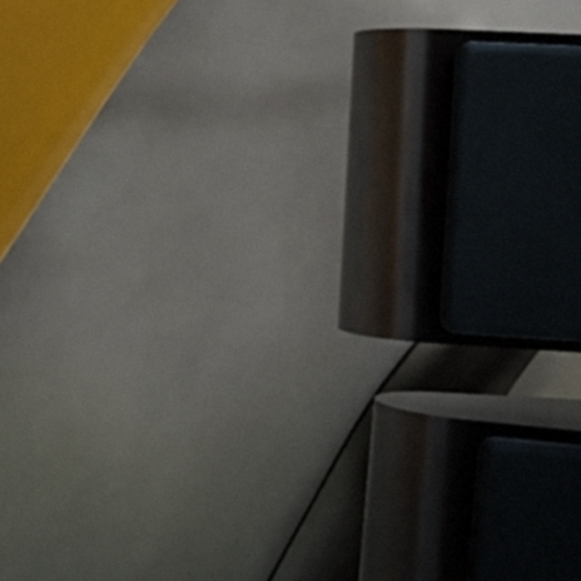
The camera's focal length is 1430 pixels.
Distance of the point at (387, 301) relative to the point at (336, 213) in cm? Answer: 6.5 cm
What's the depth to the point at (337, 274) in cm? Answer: 17.9 cm
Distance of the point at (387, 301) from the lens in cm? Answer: 11.2 cm
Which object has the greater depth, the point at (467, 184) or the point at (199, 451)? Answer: the point at (199, 451)
